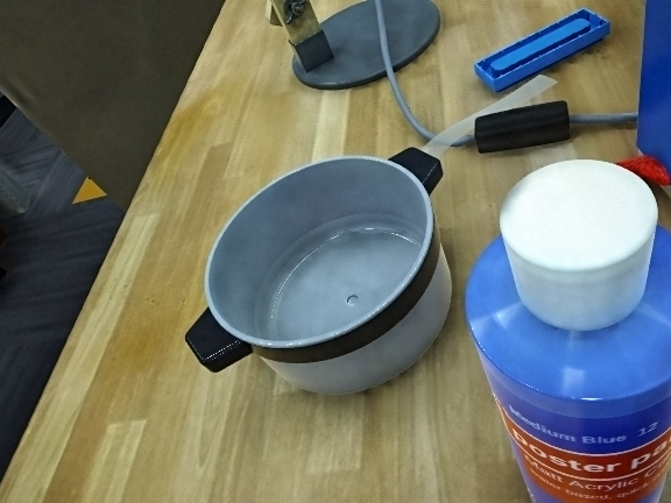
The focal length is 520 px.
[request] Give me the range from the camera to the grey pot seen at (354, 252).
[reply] 13.1 in
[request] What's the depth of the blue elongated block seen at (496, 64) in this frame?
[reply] 15.1 in
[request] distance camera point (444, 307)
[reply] 10.7 in
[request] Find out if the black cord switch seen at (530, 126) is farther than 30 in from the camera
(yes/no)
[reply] No
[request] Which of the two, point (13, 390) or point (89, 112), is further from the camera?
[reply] Point (13, 390)
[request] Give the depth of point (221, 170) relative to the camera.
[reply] 17.9 in
